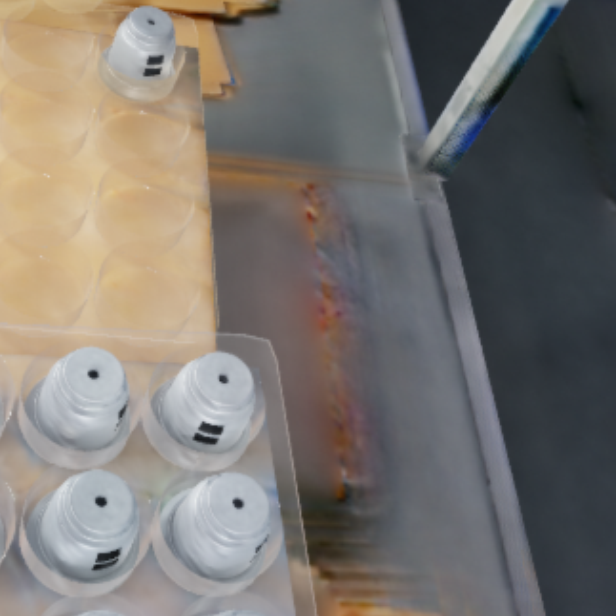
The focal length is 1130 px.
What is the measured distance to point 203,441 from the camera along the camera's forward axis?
0.932 metres

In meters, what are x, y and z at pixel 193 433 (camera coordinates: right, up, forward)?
(-0.094, -0.103, 0.923)

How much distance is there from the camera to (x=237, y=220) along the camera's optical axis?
154.0 centimetres

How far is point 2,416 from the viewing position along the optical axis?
0.911 metres

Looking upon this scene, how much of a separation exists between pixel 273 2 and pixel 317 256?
0.492 meters

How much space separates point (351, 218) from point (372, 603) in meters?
0.547

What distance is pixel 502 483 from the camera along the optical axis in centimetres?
144.5

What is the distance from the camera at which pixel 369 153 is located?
1.686 m

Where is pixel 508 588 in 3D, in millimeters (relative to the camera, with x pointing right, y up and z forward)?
(229, -325, 1378)

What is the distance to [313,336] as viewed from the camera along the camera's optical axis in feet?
4.850

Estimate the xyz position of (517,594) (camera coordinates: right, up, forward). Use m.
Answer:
(0.238, -0.330, 1.370)

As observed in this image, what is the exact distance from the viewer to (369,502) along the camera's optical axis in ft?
4.517

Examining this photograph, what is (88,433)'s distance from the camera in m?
0.885

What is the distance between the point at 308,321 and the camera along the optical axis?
1488 millimetres
